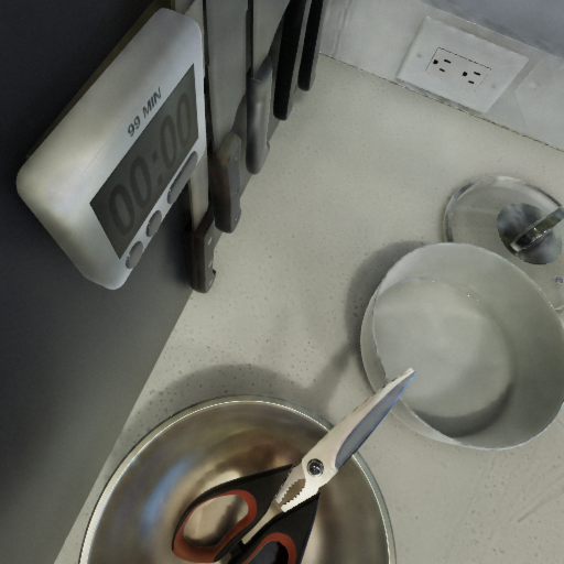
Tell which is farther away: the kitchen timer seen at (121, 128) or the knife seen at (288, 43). the knife
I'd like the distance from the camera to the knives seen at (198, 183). 235 mm
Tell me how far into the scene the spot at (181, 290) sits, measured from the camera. 344 mm
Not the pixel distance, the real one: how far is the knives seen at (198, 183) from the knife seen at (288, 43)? 152 mm
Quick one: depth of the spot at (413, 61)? 495 mm
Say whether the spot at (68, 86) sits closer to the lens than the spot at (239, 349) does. yes
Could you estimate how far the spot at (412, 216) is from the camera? 460 mm
